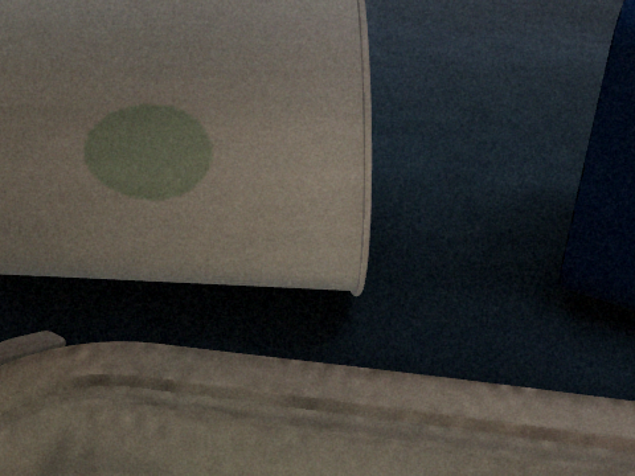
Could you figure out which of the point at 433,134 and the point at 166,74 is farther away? The point at 433,134
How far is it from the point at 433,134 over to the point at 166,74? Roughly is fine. 13 cm
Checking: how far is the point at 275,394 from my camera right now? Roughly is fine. 10 cm
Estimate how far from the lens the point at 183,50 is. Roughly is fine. 11 cm
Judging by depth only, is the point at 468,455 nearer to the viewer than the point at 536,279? Yes
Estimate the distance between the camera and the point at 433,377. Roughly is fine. 10 cm
